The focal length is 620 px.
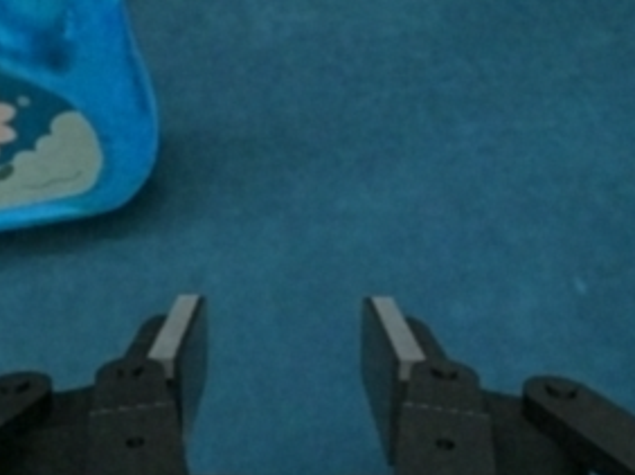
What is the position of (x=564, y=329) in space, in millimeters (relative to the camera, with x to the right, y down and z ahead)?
(103, 37, 275)

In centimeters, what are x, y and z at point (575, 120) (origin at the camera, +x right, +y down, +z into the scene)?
(13.4, -6.3, 32.8)

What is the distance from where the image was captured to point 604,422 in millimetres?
103

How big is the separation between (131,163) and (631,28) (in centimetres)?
29.7

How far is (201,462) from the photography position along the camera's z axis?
247 millimetres

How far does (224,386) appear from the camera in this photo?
0.260m

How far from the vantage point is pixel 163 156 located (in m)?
0.313

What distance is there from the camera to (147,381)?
0.356 feet

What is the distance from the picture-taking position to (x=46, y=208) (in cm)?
27.1

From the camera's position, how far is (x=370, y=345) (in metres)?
0.147

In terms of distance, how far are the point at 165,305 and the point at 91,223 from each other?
5.9 centimetres

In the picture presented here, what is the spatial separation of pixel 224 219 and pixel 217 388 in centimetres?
7.9

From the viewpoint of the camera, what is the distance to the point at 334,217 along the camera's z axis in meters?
0.298

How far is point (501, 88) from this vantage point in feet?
1.109

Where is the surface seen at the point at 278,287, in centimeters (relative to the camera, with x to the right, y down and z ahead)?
(-1.9, 2.1, 28.1)
